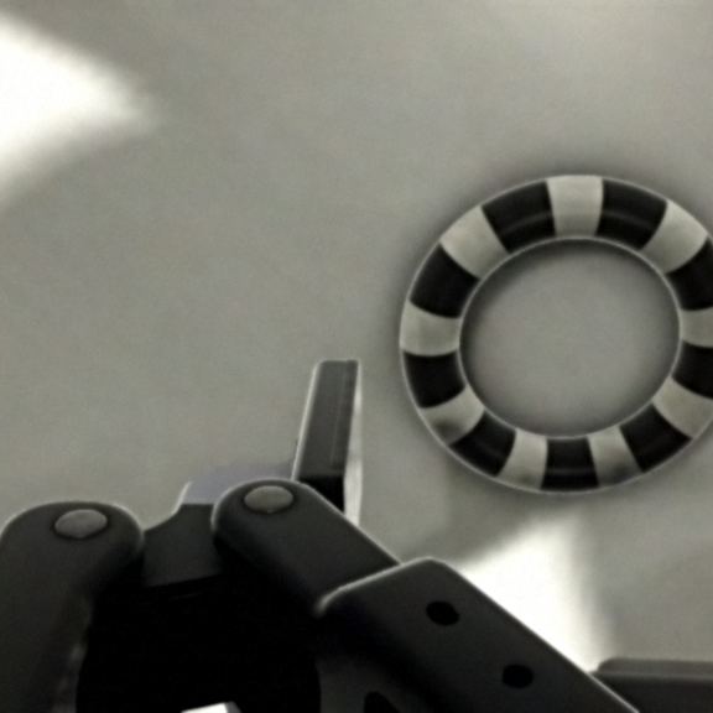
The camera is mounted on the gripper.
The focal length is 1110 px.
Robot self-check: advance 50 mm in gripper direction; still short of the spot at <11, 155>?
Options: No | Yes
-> No
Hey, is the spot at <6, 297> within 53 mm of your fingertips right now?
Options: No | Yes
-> No
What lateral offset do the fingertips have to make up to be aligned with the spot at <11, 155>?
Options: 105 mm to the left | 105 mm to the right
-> 105 mm to the left
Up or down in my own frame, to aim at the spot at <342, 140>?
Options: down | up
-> up
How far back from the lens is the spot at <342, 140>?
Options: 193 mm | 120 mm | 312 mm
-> 193 mm
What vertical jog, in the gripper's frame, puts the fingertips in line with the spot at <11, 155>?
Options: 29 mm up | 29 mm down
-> 29 mm up
